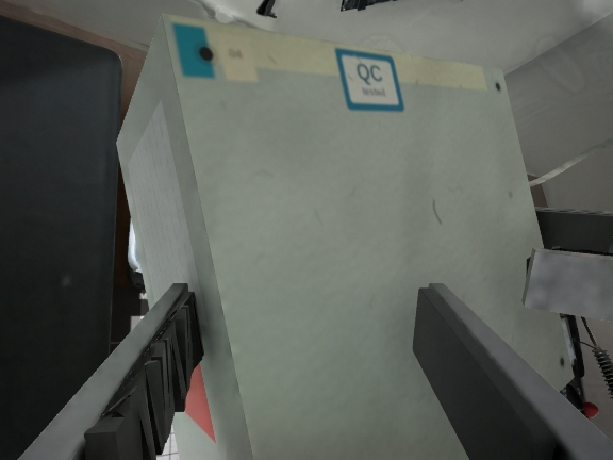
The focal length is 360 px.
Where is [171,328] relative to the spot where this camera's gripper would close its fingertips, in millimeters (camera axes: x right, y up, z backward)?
(-28, 3, 23)

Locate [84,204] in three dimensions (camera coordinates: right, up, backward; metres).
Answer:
(-0.149, 0.017, -0.237)

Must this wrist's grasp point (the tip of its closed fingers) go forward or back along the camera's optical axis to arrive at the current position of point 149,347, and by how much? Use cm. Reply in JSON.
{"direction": "back", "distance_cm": 3.0}

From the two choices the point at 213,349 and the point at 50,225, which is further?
the point at 50,225

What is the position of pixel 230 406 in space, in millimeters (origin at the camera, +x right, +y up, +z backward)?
(-19, -43, -87)

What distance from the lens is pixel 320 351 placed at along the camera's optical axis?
9.4 centimetres

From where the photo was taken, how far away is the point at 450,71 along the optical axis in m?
0.15

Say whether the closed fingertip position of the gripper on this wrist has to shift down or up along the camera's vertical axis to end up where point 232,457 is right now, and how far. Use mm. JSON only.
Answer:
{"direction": "down", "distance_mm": 35}

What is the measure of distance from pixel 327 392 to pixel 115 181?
0.740 feet

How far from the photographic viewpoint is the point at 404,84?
0.426 feet

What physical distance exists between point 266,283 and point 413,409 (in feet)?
0.20

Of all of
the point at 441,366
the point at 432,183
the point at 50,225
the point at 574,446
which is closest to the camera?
the point at 574,446

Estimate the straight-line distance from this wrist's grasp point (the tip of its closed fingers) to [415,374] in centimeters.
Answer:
4.2

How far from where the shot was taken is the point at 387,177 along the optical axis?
0.387ft

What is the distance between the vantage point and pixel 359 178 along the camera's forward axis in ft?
0.36

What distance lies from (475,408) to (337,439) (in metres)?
0.04

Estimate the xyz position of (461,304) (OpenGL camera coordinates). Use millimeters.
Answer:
(36, -17, -85)

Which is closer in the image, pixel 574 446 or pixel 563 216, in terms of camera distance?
pixel 574 446

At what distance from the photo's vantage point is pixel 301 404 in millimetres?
89

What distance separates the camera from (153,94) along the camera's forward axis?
9.8 centimetres

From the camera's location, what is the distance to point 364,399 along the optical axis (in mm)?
100

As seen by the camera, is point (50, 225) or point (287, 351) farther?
point (50, 225)

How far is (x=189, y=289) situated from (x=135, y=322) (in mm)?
211

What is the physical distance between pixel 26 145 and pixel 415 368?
25.9 cm

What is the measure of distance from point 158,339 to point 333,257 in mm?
50

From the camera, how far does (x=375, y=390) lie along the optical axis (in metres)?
0.10

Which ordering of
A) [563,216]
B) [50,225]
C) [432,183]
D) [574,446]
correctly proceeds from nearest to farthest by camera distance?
[574,446] → [432,183] → [563,216] → [50,225]
